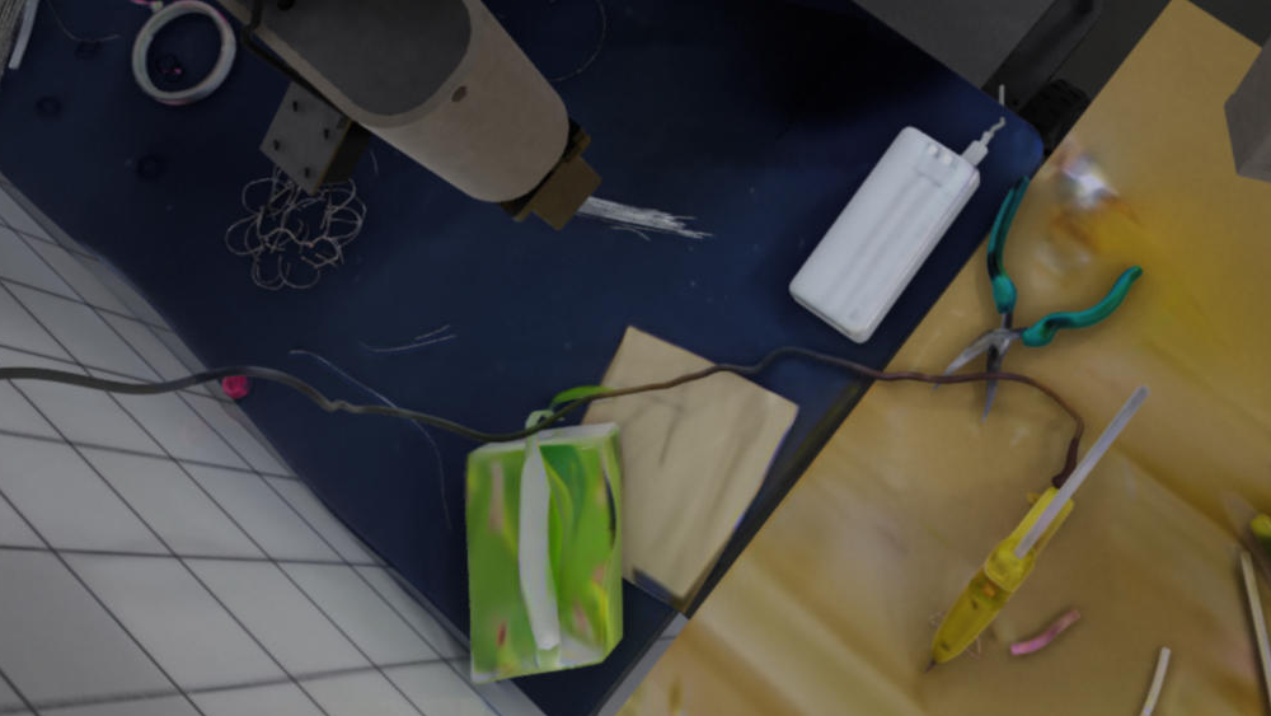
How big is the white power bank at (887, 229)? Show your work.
True size ~ 15.1 cm
Edge pixels: (823, 319), (947, 148)
Size in pixels = sqrt((947 - 823)**2 + (319 - 148)**2) = 211 px
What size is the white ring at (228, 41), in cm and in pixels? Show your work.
True size ~ 9.1 cm
Edge pixels: (144, 91), (221, 14)
Size in pixels = sqrt((221 - 144)**2 + (91 - 14)**2) = 109 px
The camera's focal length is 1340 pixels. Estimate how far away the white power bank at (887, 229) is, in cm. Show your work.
Distance = focal length * true size / size in pixels = 1340 * 15.1 / 211 = 95.9 cm
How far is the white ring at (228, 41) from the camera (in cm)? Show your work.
Distance = focal length * true size / size in pixels = 1340 * 9.1 / 109 = 111.9 cm
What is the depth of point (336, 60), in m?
0.368
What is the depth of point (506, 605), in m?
0.904
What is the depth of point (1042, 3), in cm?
139.0
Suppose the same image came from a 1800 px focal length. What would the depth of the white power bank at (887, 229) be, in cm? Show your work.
Distance = focal length * true size / size in pixels = 1800 * 15.1 / 211 = 128.8 cm
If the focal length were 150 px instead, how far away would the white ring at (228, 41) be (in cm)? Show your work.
Distance = focal length * true size / size in pixels = 150 * 9.1 / 109 = 12.5 cm
